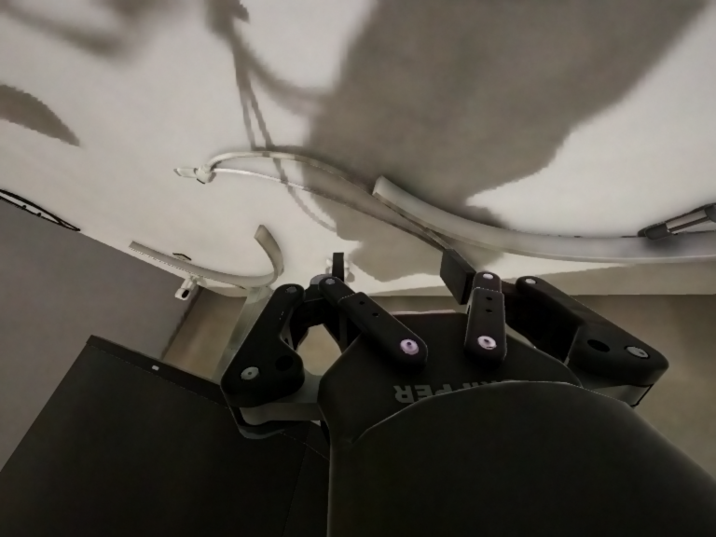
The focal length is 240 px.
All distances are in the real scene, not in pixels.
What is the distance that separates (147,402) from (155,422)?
4.2 cm

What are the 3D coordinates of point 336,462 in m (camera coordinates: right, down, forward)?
(-0.005, 0.043, 0.053)

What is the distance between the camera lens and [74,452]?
1.176ft

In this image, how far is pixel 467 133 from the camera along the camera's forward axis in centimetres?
14.7

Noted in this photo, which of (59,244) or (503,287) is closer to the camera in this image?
(503,287)

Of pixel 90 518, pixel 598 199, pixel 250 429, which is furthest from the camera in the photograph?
pixel 90 518

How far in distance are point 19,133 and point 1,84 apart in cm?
9.0

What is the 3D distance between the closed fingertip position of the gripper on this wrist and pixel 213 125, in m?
0.174

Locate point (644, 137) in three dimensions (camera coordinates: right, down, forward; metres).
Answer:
(0.151, -0.069, 0.126)

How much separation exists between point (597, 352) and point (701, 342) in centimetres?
28.2

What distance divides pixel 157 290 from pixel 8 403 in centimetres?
42.3

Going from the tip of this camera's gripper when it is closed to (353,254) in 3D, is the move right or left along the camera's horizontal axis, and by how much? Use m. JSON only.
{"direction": "left", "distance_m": 0.030}

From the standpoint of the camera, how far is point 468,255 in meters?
0.258

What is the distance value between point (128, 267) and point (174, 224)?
710mm

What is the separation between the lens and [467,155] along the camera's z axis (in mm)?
159

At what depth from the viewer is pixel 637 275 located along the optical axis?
0.721 ft

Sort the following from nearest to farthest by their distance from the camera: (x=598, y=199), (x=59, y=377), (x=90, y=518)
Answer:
(x=598, y=199) → (x=90, y=518) → (x=59, y=377)

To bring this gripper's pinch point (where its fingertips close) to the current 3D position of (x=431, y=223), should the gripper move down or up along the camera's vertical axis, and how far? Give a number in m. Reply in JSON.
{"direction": "up", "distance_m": 0.031}

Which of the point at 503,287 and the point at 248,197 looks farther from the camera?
the point at 248,197

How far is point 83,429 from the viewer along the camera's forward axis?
375 millimetres

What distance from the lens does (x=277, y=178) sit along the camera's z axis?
0.728 feet

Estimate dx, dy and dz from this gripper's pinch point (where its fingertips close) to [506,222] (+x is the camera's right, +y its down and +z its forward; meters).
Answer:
(0.101, -0.032, 0.027)

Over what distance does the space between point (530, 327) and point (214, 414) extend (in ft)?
1.080

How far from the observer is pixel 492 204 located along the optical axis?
0.190 meters

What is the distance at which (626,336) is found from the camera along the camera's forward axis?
0.085 m

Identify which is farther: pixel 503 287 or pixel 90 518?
pixel 90 518

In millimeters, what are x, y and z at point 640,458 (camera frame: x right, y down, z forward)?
(37, 25, 32)
